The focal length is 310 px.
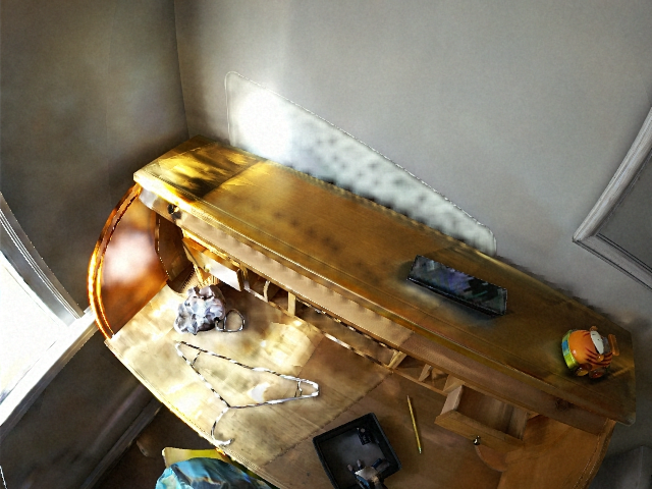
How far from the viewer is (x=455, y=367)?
18.32 inches

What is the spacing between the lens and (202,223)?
0.626 metres

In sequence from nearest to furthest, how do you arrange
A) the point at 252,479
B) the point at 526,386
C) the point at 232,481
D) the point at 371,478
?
1. the point at 371,478
2. the point at 526,386
3. the point at 232,481
4. the point at 252,479

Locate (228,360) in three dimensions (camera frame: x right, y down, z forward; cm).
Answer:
(-27.1, 32.2, 79.0)

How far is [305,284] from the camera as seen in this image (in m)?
0.552

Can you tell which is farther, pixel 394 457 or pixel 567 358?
pixel 394 457

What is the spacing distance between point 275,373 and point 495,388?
0.558m

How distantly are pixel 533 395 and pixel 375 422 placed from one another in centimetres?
39.4

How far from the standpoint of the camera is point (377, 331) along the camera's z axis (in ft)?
1.666

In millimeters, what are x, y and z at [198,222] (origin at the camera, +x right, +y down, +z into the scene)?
(-277, -47, 629)

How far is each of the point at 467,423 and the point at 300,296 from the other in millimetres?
432

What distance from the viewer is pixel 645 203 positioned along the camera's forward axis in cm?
33.5

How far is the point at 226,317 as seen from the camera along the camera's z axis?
2.882 ft

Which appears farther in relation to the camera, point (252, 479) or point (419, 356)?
point (252, 479)

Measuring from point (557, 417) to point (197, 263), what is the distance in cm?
93.0

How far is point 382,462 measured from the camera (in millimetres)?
629

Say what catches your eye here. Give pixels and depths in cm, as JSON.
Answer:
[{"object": "drawstring bag", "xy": [198, 305], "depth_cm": 79.8}, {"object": "black plastic tray", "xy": [349, 445], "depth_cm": 66.5}, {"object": "dark rectangular slab", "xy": [456, 287], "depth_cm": 48.7}]

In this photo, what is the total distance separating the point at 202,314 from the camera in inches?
31.26
